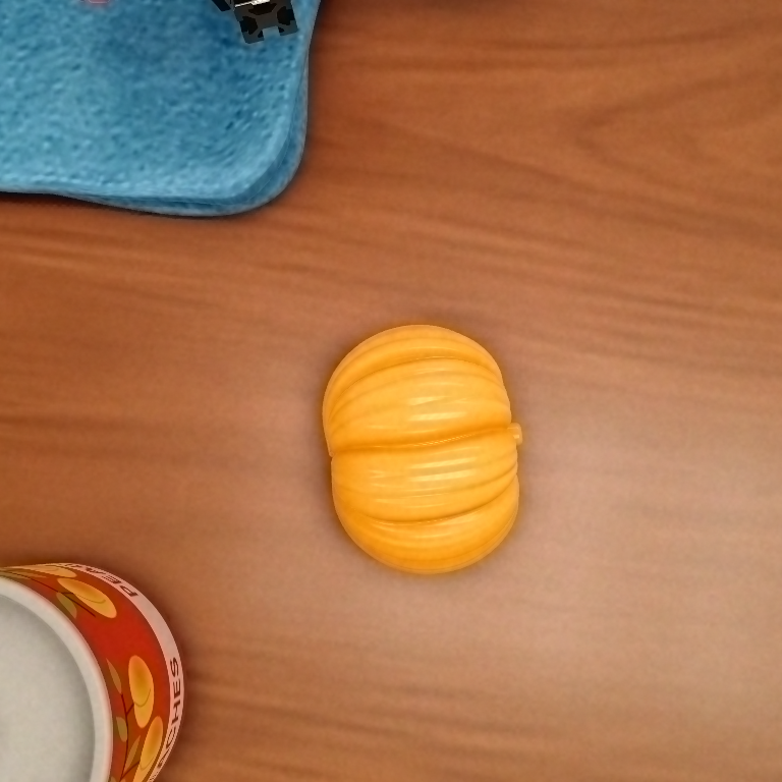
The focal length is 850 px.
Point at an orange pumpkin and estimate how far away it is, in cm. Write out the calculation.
Position in the image: (442, 451)
Edges: (408, 326), (442, 572)
Size in pixels = sqrt((442 - 408)^2 + (572 - 326)^2) = 248 px
True size ≈ 5.9 cm
Distance = focal length * true size / size in pixels = 850 * 5.9 / 248 = 20.2 cm
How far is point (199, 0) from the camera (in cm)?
22.6
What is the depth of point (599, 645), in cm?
20.7
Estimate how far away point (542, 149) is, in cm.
22.9
